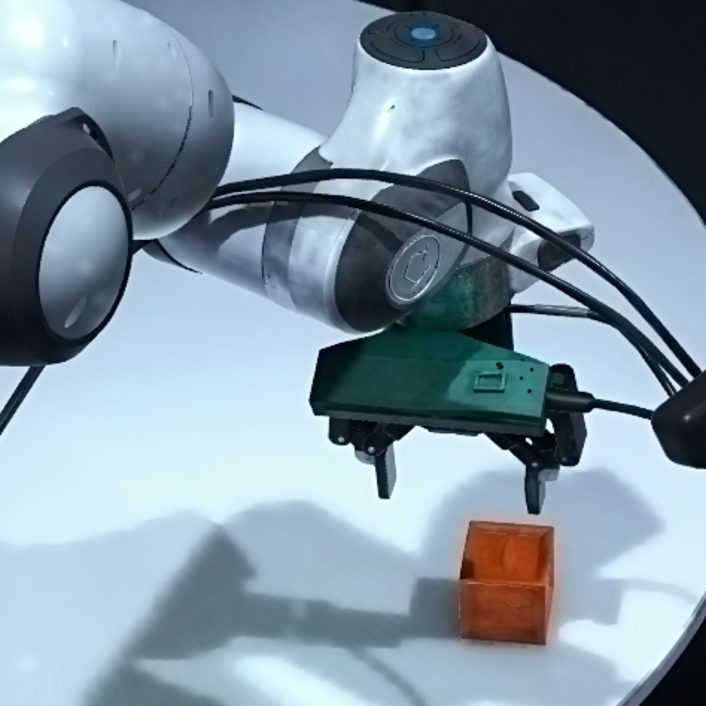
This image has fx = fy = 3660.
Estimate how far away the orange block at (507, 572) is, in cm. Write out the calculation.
Real span ≈ 7.4 cm
Edge pixels: (502, 641), (511, 523)
Apparent span = √((511 - 502)² + (641 - 523)²) = 118 px
Distance from the camera = focal length · real span / apparent span = 3660 · 7.4 / 118 = 229.5 cm
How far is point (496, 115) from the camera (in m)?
1.99
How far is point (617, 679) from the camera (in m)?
2.25
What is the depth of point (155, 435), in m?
2.44
